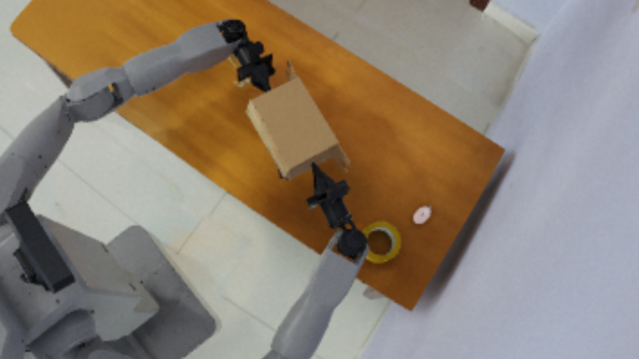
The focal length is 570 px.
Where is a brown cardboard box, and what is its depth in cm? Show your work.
Pixel: (286, 110)
Edge pixels: (265, 147), (321, 113)
Apparent span = √((321 - 265)² + (147 - 113)²) = 66 px
Physical span ≈ 16.1 cm
Depth = focal length × physical span / apparent span = 570 × 16.1 / 66 = 139.0 cm
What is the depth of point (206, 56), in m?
1.47
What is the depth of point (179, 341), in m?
1.84
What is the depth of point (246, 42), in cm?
149.1
